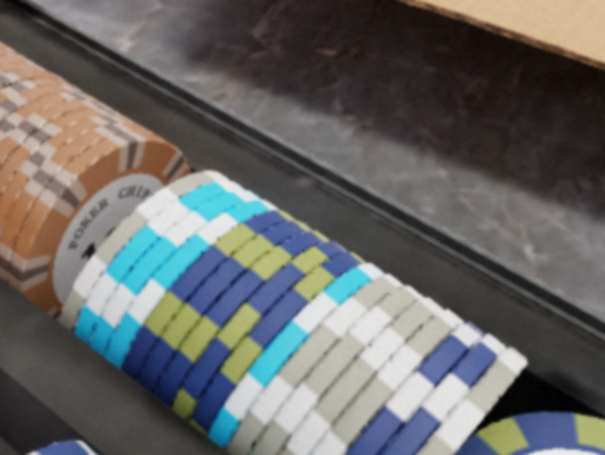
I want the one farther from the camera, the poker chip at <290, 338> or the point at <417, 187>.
My answer is the point at <417, 187>.

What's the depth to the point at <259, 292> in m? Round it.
Its depth is about 0.13 m.

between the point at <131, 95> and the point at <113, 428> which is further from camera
That's the point at <131, 95>.

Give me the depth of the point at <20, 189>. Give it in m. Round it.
The point at <20, 189> sits about 0.15 m away.

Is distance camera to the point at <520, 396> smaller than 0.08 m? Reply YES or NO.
NO

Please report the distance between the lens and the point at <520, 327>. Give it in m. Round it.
0.15 m from the camera.

